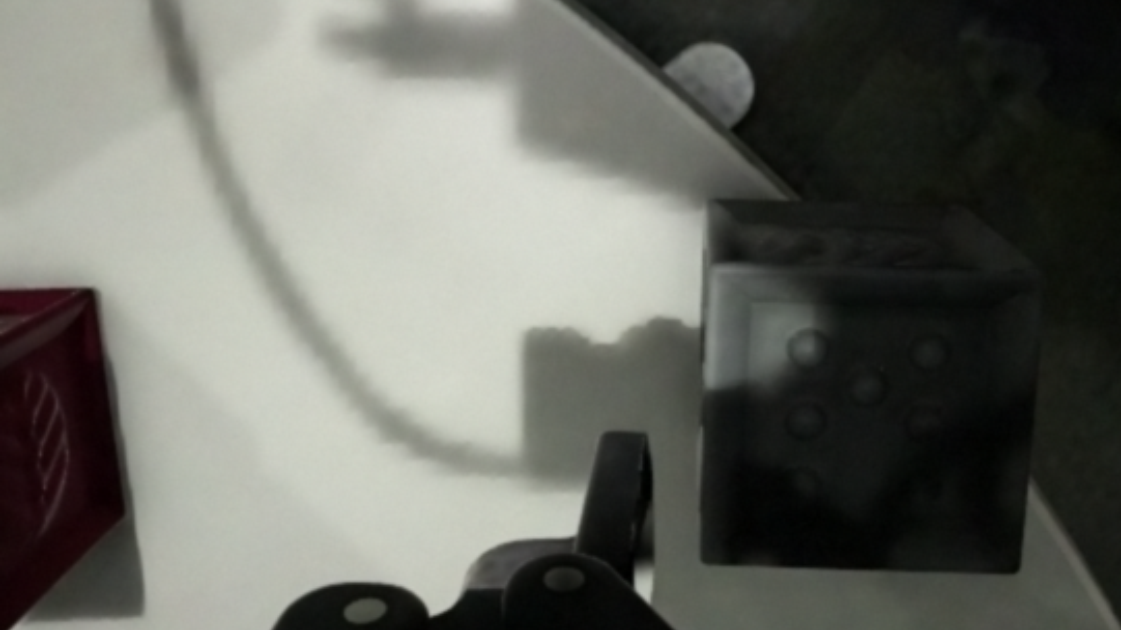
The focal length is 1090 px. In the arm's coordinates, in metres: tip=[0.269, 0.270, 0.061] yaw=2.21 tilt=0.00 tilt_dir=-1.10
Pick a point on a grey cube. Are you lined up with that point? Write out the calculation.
Grey cube: at (831, 336)
Where the gripper would land: (874, 415)
Gap right in the image ≈ -0.008 m
Gap up in the image ≈ 0.015 m
Image right, in the arm's axes = (cos(yaw), sin(yaw)) = (cos(2.21), sin(2.21)) = (-0.597, 0.803)
Image up, in the arm's axes = (-sin(yaw), cos(yaw)) = (-0.803, -0.597)
Move = gap right × image right + gap up × image up = -0.008 × (-0.597, 0.803) + 0.015 × (-0.803, -0.597) = (-0.007, -0.015) m
New position = tip + move = (0.269, 0.270) + (-0.007, -0.015) = (0.262, 0.255) m
Distance to move = √((-0.007)² + (-0.015)²) = 0.017 m
Lined up (within 0.02 m)? 0.017 < 0.02, so yes
